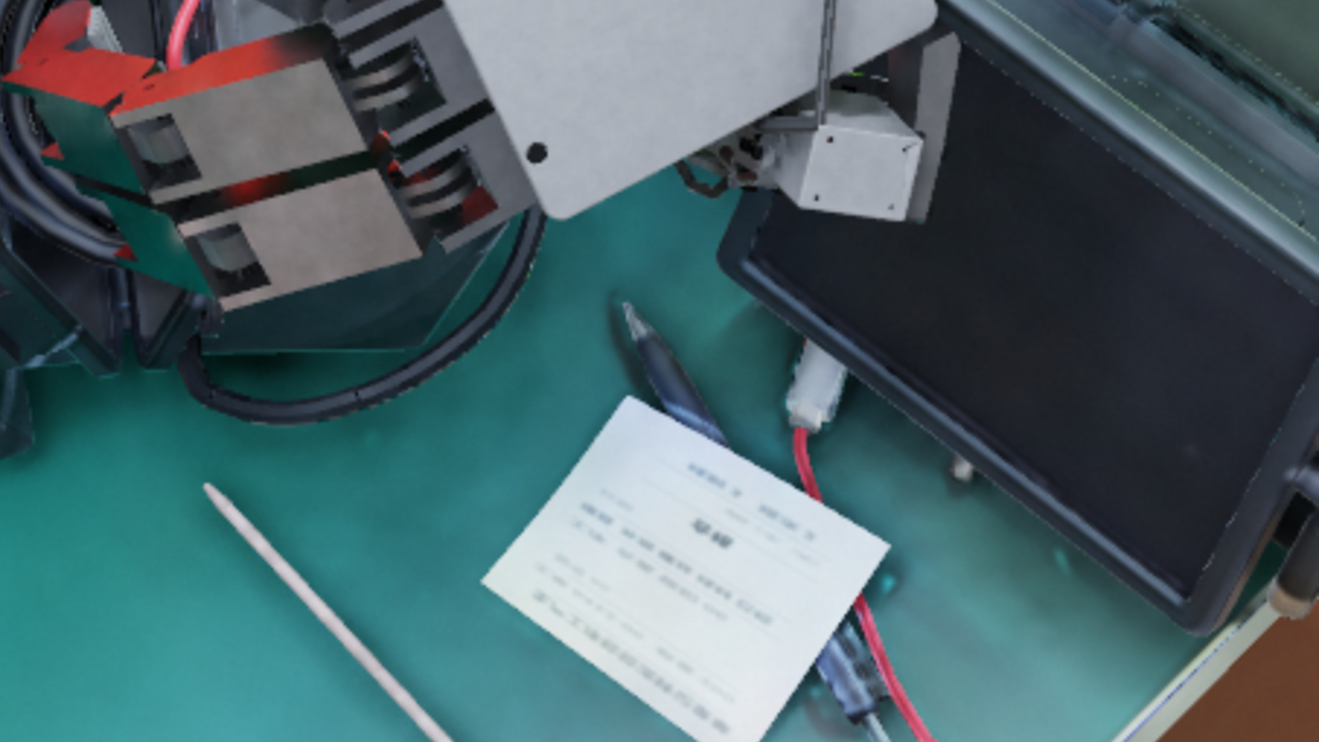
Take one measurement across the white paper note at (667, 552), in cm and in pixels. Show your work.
Physical size: about 8.4 cm
Edges: (565, 480), (815, 658)
Apparent size = sqrt((815 - 565)^2 + (658 - 480)^2) = 307 px
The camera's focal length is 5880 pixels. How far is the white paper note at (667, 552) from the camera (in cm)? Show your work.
Depth = focal length * physical size / apparent size = 5880 * 8.4 / 307 = 160.9 cm
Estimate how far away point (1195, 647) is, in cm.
152.6
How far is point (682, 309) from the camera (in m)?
1.58
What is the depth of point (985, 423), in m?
1.50
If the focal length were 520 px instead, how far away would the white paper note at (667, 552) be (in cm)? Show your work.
Depth = focal length * physical size / apparent size = 520 * 8.4 / 307 = 14.2 cm
